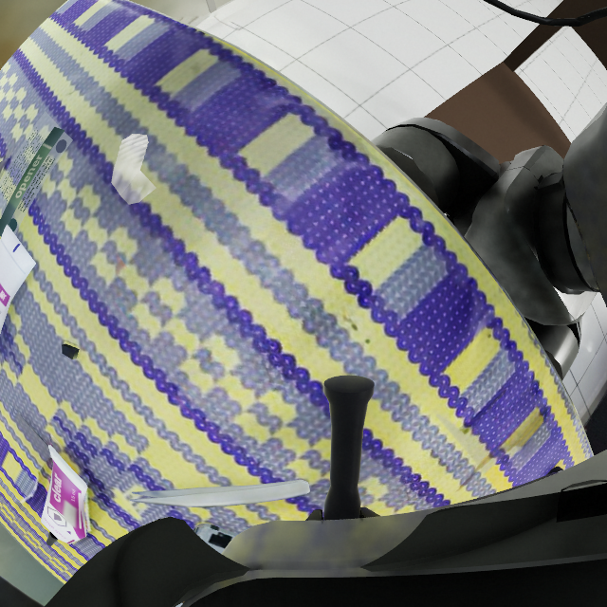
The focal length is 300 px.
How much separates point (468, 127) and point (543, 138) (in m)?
0.23

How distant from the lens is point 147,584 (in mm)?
10

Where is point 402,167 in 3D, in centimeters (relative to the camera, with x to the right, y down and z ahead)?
(7.5, -10.3, 20.3)

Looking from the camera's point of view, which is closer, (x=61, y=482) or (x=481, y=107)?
(x=61, y=482)

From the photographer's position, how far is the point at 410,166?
0.20 m

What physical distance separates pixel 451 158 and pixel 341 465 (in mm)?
230

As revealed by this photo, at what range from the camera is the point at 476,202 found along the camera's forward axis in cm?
20.4

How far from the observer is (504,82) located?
0.44 meters

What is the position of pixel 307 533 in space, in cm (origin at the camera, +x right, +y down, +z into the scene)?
(0.0, 1.8, 1.8)

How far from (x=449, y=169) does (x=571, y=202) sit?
0.12 metres

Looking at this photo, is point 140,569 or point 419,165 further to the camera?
point 419,165

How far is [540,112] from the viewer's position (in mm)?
442

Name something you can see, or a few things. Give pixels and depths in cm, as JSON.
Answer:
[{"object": "metal tweezers", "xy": [201, 498], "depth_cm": 14.0}, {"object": "clear plastic packet", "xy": [54, 144], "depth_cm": 12.5}, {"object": "milky film scrap", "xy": [128, 174], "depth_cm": 12.9}, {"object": "black screwdriver", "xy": [340, 505], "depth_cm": 8.7}]

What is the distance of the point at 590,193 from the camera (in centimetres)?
7.8

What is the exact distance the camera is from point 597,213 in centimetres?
7.9

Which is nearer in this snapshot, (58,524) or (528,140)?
(58,524)

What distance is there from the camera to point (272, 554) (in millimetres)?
14

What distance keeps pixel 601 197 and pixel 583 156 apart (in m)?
0.02
